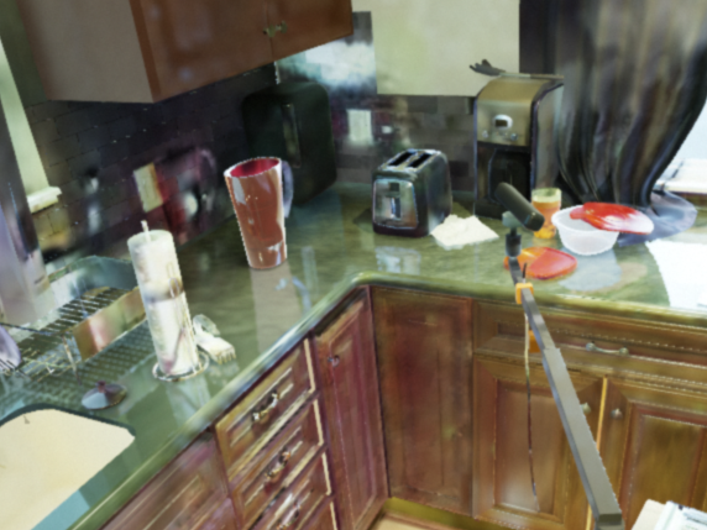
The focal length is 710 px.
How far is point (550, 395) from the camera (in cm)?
179.6
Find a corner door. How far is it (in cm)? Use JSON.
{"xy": [352, 334], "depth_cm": 183.1}
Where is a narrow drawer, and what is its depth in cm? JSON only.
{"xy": [254, 421], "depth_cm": 153.7}
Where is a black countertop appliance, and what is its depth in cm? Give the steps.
Position in the image: (276, 119)
Opposite edges: (282, 81), (296, 203)
Size in pixels = sqrt((296 - 282)^2 + (203 - 81)^2) = 123 px
Real size: about 38.3 cm
Distance = focal length * real size / size in pixels = 710 * 38.3 / 123 = 221.1 cm
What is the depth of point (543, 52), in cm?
191.7
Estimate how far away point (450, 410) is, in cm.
198.2
